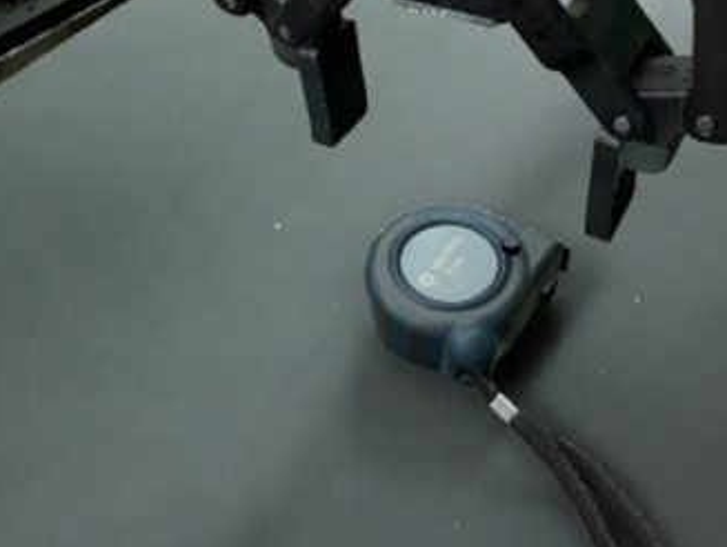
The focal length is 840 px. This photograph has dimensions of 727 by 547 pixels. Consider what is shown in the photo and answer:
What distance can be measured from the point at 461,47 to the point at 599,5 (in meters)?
0.250

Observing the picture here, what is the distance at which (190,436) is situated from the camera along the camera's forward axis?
11.79 inches

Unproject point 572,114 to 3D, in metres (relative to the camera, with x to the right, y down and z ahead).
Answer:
(0.099, -0.075, 0.388)

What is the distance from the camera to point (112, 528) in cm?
28.1

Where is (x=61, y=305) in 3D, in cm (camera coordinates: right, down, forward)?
(-12.3, 1.2, 34.6)

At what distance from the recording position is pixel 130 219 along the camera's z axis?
1.229 ft

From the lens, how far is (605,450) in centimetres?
27.8

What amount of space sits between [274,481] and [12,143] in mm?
241

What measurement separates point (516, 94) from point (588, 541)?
0.220 meters

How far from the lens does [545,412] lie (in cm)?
28.9

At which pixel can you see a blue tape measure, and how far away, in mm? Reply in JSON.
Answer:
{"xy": [454, 307], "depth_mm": 281}

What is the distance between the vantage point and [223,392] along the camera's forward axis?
310 mm

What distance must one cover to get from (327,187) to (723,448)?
0.191m

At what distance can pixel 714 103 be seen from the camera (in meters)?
0.176

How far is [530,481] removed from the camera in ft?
0.900
